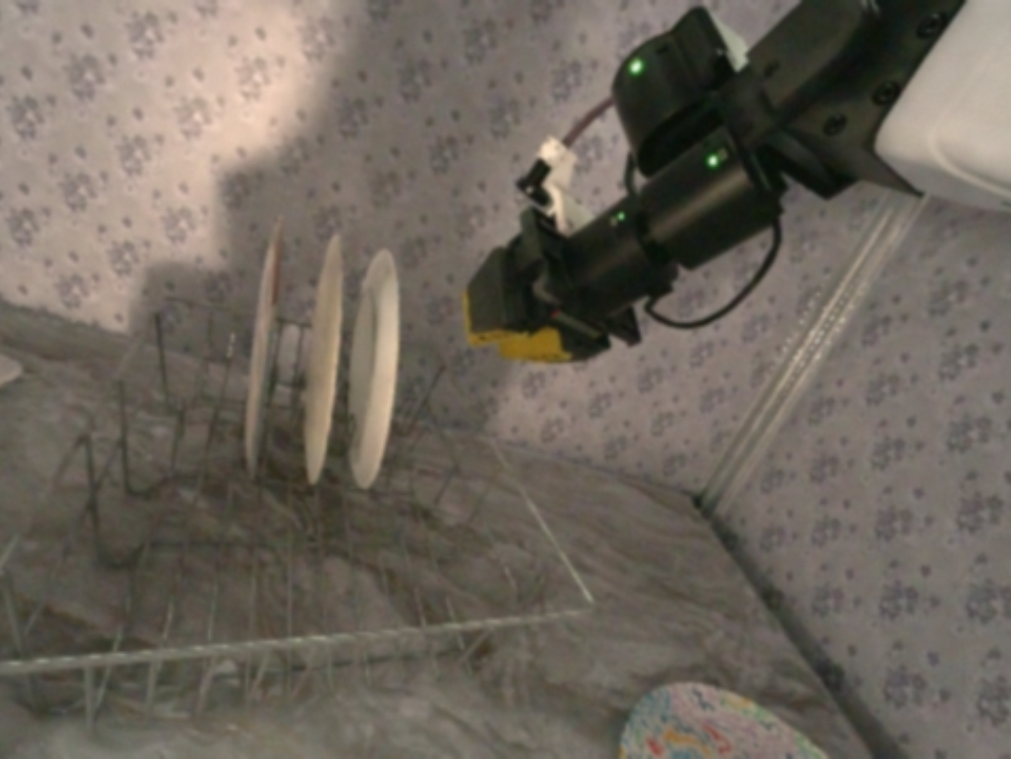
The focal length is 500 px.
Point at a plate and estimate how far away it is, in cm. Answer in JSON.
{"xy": [258, 340], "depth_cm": 37.5}
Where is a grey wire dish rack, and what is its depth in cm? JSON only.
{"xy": [1, 566], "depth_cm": 23.5}
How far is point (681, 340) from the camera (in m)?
0.758
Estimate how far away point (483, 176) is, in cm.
64.0
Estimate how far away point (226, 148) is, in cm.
60.1
